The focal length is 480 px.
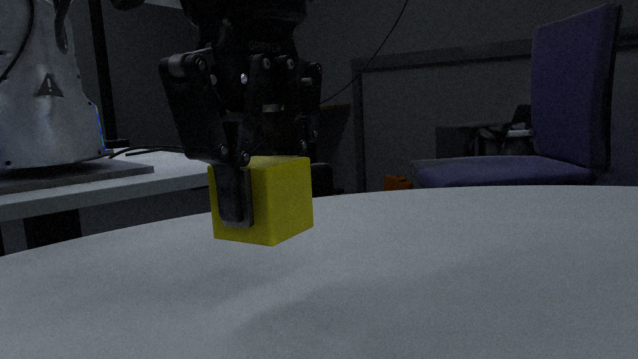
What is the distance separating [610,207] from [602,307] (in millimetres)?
274

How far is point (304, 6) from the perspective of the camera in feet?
0.951

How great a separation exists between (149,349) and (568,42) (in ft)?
5.658

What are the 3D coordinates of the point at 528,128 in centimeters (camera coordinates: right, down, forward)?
(88.6, -21.8, 202.4)

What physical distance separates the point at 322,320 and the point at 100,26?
120.5 cm

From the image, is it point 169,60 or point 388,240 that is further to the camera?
point 388,240

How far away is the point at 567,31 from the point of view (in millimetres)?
1619

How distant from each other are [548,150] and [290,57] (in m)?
1.734

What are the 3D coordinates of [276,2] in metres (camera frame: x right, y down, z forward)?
(-0.024, -0.100, 0.271)

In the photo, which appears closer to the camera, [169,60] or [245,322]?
[169,60]

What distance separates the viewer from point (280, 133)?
0.331 metres

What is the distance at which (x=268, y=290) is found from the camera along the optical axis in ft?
1.137

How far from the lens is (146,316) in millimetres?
316

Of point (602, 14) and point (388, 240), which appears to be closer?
point (388, 240)

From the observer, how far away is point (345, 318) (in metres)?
0.296

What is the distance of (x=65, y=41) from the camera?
0.386m

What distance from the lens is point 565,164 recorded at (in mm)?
1630
